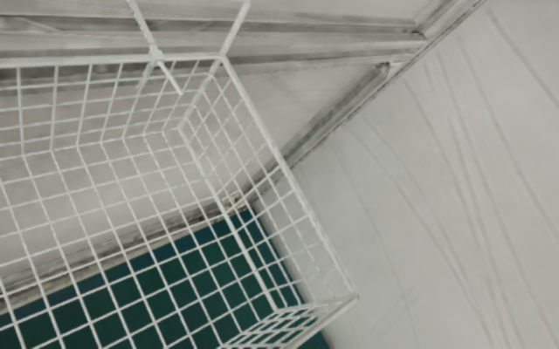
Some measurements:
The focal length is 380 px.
Judge whether point (x=440, y=32) lies more than 20 centimetres away from the camera. Return a boolean. Answer: True
Is point (x=543, y=333) less than 17 centimetres away from where the picture was taken? Return a boolean. Answer: False
What's the as-the-crow-flies distance from the white wire basket at pixel (x=154, y=58) to point (x=543, y=333) in cm? A rough figure will do. Don't use digits. Answer: Forty-six centimetres
depth from camera for the white wire basket at pixel (x=154, y=58)
I need it in cm. A rough figure will do. Don't use digits. Answer: Eighteen centimetres
What's the extra depth of point (x=438, y=67) beyond point (x=161, y=115) in cm? A rough figure will do. Don't use digits. Answer: Ten centimetres
Give me the depth of point (x=13, y=152). I need it in cm. A rough figure will do. Don't use digits. Answer: Twenty-six centimetres
